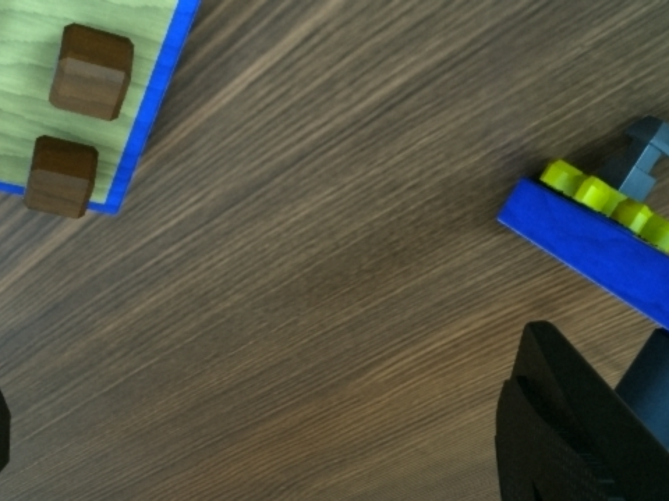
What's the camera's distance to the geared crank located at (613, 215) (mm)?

213

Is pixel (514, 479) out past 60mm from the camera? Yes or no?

yes

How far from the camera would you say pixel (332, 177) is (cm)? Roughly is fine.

23

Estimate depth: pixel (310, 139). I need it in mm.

222

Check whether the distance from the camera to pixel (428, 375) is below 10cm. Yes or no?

no

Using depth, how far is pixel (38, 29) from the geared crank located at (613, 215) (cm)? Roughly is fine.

13

